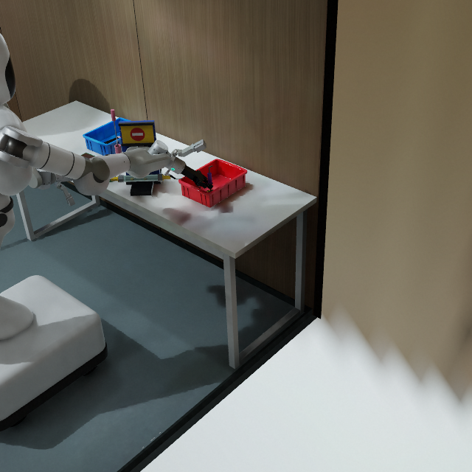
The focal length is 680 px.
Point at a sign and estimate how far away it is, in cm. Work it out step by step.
Location: (130, 136)
Endpoints: (121, 134), (153, 133)
Apparent span = √((153 − 121)² + (134 − 133)²) = 32 px
Physical span ≈ 12.9 cm
Depth = focal length × physical span ÷ apparent span = 680 × 12.9 ÷ 32 = 274.1 cm
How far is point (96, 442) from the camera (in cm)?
256.9
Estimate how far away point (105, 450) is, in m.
2.539
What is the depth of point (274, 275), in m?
3.180
